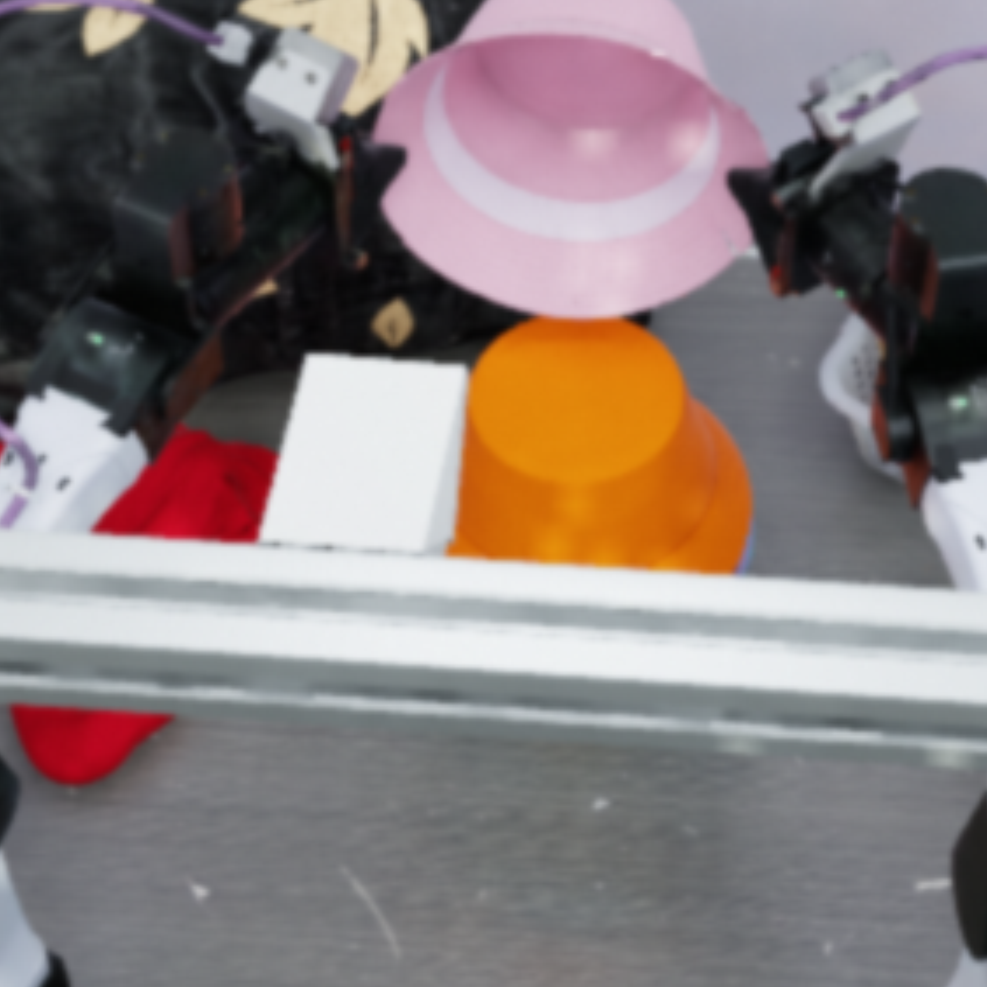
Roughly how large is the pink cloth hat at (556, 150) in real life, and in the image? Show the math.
Actual span ≈ 21.9 cm
Opposite edges: (470, 21), (659, 304)
Span in the image = √((659 - 470)² + (304 - 21)²) = 340 px
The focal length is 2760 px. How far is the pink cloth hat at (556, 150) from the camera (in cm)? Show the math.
Distance = focal length × actual span / span in the image = 2760 × 21.9 / 340 = 177.8 cm
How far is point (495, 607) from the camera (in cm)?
83.0
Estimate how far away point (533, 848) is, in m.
1.885
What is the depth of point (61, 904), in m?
1.857
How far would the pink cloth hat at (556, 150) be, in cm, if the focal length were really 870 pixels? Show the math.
Distance = focal length × actual span / span in the image = 870 × 21.9 / 340 = 56.0 cm
